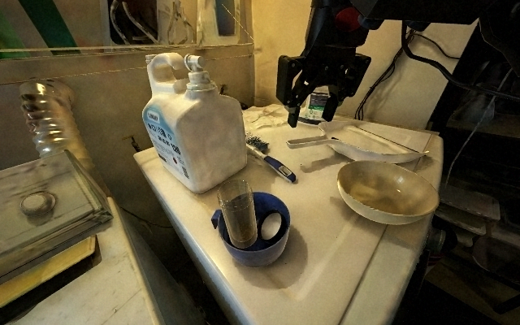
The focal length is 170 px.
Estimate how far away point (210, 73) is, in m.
0.92
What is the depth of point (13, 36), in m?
0.42
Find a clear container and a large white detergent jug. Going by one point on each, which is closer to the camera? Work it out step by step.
Clear container: at (244, 226), depth: about 23.7 cm
Large white detergent jug: at (194, 156), depth: about 32.0 cm
Compare the depths: 23.7 < 32.0
Closer: clear container
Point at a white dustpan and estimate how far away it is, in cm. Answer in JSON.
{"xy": [373, 149], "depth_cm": 47.4}
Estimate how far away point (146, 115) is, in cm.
36.5
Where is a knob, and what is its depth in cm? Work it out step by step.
Location: (45, 204)
Edges: (35, 193), (40, 215)
Size in pixels = sqrt((40 - 35)^2 + (215 - 193)^2) = 23 px
Real size: about 4.6 cm
Depth = focal length * real size / size in pixels = 170 * 4.6 / 23 = 34.0 cm
